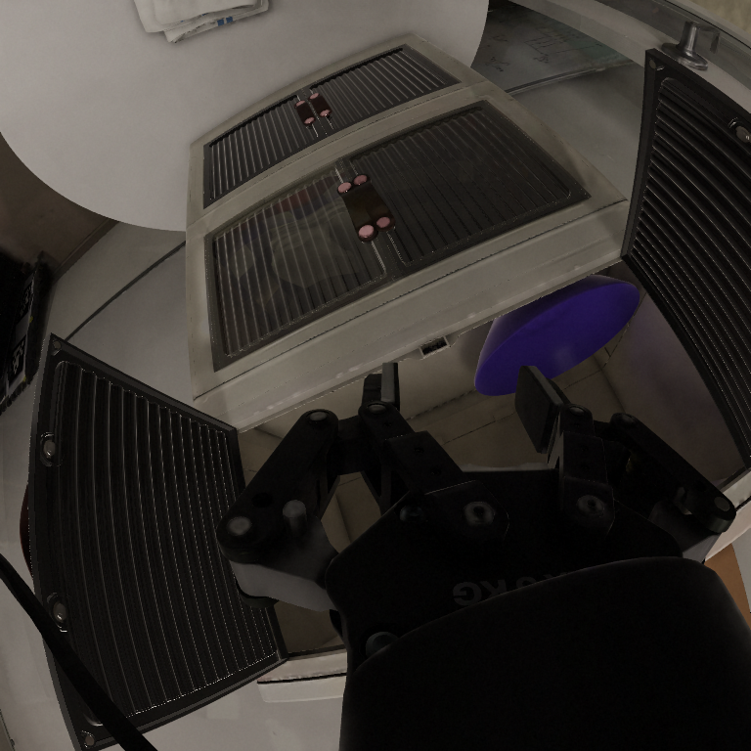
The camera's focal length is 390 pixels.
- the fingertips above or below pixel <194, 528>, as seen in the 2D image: above
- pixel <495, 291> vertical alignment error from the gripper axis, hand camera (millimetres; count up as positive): 11
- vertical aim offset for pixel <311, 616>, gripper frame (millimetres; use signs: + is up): -304
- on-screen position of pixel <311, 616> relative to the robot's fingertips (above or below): below
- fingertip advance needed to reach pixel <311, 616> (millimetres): 56
